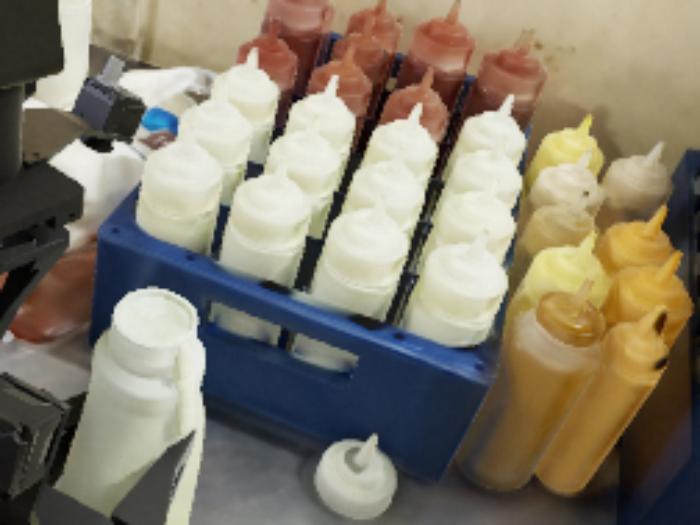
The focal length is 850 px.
Of pixel x=190, y=162 and pixel x=609, y=512, the one in front from the camera's view is pixel x=190, y=162.
The distance from the camera to the white sauce bottle seen at x=270, y=251 is 57.6 cm.
Depth comparison of pixel x=123, y=479 and the off-white nozzle cap seen at x=345, y=462: the farther is the off-white nozzle cap seen at x=345, y=462.
Pixel x=234, y=381 is at a depth of 62.4 cm.
The distance separating the white sauce bottle seen at x=270, y=251 and the off-white nozzle cap seen at x=345, y=462 is roughly 15.3 cm.
